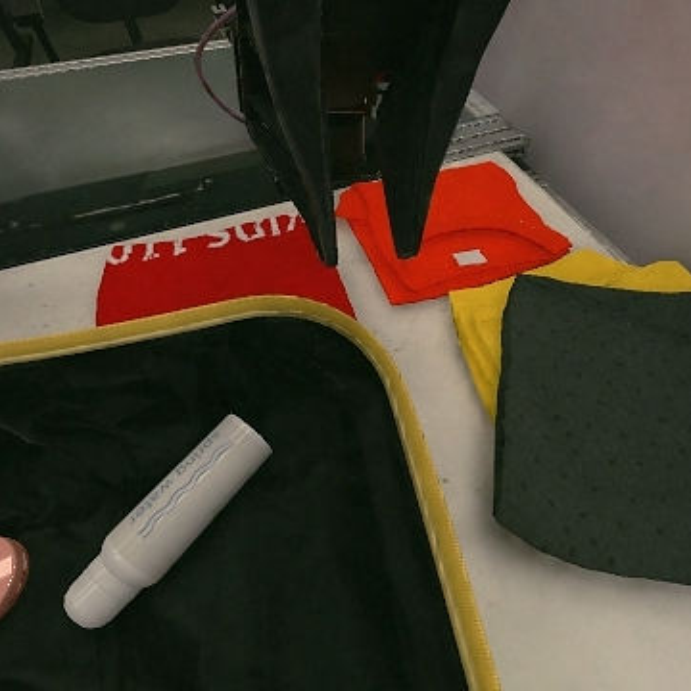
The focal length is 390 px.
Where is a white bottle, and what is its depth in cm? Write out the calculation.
Location: (141, 557)
Edge pixels: (162, 481), (207, 526)
Size in the image = sqrt((207 - 162)^2 + (526 - 481)^2) = 64 px
Actual size ≈ 4.2 cm
Distance = focal length * actual size / size in the image = 390 * 4.2 / 64 = 25.6 cm
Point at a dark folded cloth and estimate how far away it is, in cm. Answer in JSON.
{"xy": [609, 404], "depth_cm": 30.8}
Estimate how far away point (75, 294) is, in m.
0.425
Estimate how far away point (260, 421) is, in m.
0.302
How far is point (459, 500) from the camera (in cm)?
30.7
